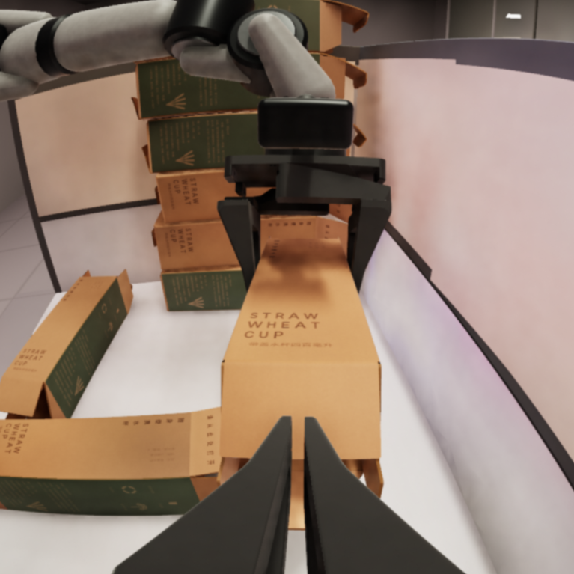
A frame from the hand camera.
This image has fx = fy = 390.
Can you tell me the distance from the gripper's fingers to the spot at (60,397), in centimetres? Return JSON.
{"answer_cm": 34.6}
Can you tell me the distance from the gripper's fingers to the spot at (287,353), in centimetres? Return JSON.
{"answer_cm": 4.7}
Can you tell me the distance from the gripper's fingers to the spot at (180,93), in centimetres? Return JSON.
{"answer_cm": 39.6}
